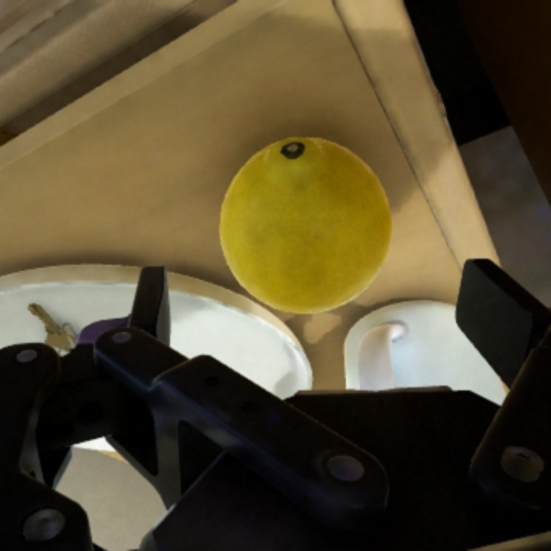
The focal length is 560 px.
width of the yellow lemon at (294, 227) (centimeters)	6.5
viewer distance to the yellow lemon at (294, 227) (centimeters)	19.4
